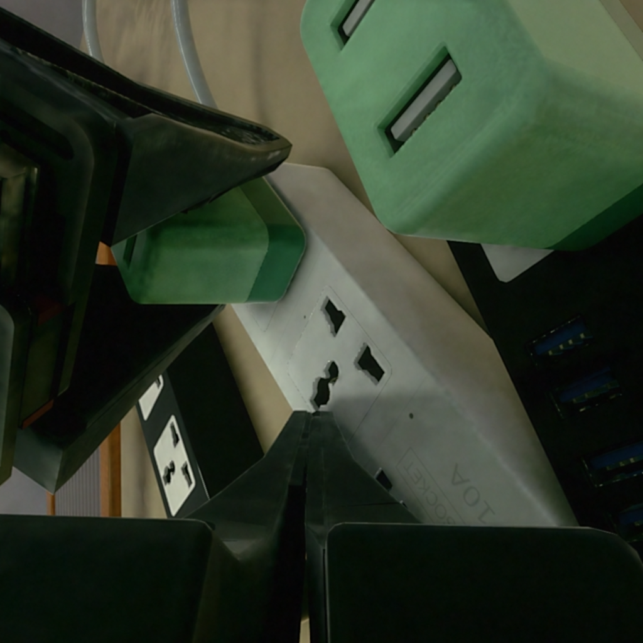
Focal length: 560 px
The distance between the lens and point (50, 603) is 3.4 cm.
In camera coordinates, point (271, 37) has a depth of 22.7 cm.
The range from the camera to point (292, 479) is 10.0 cm.
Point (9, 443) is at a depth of 10.3 cm.
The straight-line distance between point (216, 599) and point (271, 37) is 23.1 cm.
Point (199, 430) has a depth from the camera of 23.7 cm.
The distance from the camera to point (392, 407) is 13.5 cm.
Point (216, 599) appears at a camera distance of 4.0 cm.
